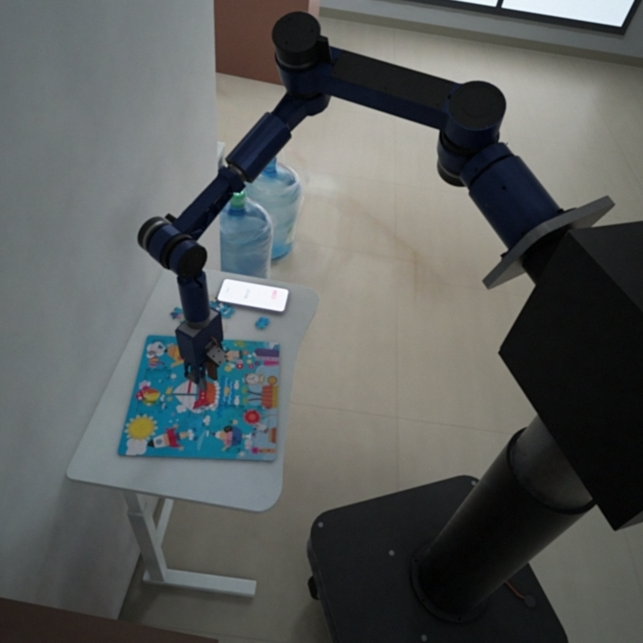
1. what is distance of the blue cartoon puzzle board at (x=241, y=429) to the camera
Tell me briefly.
1.10 m, roughly.
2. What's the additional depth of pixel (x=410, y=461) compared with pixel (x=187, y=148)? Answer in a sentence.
It's 0.56 m farther away.
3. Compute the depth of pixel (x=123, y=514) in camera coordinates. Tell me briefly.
Looks like 1.42 m.
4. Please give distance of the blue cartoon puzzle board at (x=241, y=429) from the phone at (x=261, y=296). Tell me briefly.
roughly 0.38 m
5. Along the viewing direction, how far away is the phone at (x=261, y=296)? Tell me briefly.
Looks like 1.35 m.
